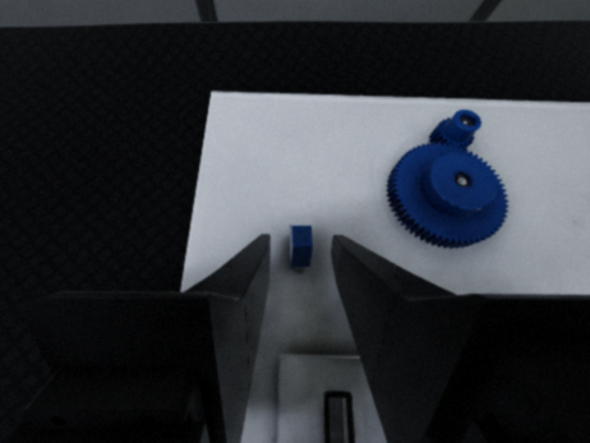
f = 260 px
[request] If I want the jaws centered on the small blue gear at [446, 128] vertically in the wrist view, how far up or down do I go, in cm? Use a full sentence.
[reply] In the eye-in-hand camera, the up/down gap between the gripper's aim and the small blue gear at [446, 128] is 4.4 cm up.
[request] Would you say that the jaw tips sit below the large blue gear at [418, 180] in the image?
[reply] Yes.
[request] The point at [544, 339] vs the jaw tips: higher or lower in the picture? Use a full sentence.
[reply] In the picture, the point at [544, 339] appears lower than the jaw tips.
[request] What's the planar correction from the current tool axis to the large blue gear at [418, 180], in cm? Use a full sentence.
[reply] The sideways and vertical offset from the gripper's axis to the large blue gear at [418, 180] is 6.8 cm to the right and 1.9 cm up.
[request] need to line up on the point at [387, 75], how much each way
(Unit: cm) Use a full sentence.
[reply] In the wrist camera view, aligning the jaws with the point at [387, 75] takes a move of 7.2 cm to the right and 7.6 cm up.
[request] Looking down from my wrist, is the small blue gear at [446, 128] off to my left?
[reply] no
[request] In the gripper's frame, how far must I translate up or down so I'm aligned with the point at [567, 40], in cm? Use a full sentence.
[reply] The up/down move of the end effector in its own frame that lines it up with the point at [567, 40] is 10.4 cm up.
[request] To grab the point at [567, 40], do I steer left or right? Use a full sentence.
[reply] To bring the tool in line with the point at [567, 40], nudge it right.
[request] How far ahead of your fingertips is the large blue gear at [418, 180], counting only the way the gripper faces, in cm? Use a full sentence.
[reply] Projected onto the approach axis, the distance from the fingertips to the large blue gear at [418, 180] comes to 3.9 cm.
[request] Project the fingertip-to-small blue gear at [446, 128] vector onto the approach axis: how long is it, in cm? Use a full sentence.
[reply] The approach depth from the fingertips to the small blue gear at [446, 128] is about 6.1 cm.
